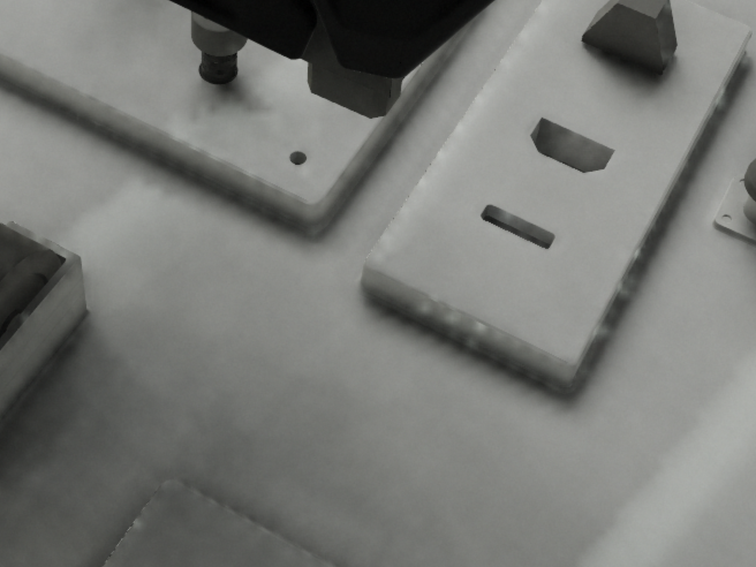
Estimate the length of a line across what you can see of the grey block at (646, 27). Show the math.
True span: about 2.0 cm
Edges: (600, 8), (676, 40)
Apparent span = sqrt((676 - 600)^2 + (40 - 8)^2) = 82 px
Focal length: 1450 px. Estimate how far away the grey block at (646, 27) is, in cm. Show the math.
Depth = focal length * true span / apparent span = 1450 * 2.0 / 82 = 35.4 cm
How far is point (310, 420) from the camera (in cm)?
29.3
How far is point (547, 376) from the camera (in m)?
0.303
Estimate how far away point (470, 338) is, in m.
0.307
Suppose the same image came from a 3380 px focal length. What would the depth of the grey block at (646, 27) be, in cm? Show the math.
Depth = focal length * true span / apparent span = 3380 * 2.0 / 82 = 82.4 cm
